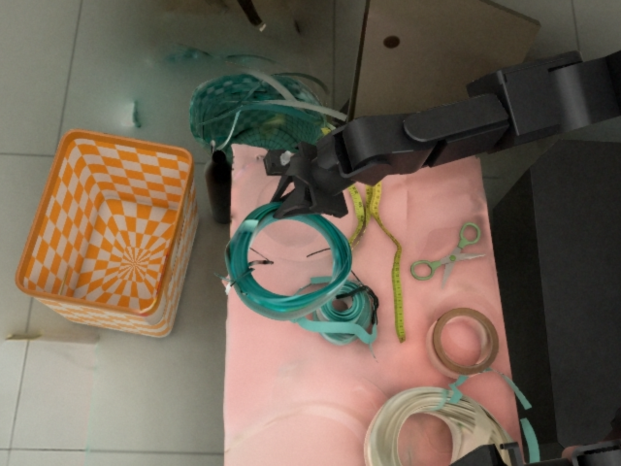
The range from the camera to the large teal strip coil at column 277, row 312 is 88.4 cm.
The yellow measuring tape at column 375, row 198 has a depth from the camera of 112.3 cm.
The spot at pixel column 484, row 52 is at a depth of 127.5 cm.
The camera sees the turquoise strip at column 332, row 326 at a depth of 98.2 cm.
Along the camera's viewing axis, the brown tape roll at column 485, row 337 is 104.0 cm out.
The Euclidean distance from the turquoise strip at column 332, row 326 to the yellow measuring tape at column 375, row 198 measures 25.2 cm.
Of the spot at pixel column 289, row 124 and the green handled scissors at column 447, row 271, the shallower in depth is the green handled scissors at column 447, row 271.
Given the spot at pixel column 420, row 295 and the spot at pixel column 73, row 444, the farther one from the lens is the spot at pixel column 73, row 444.
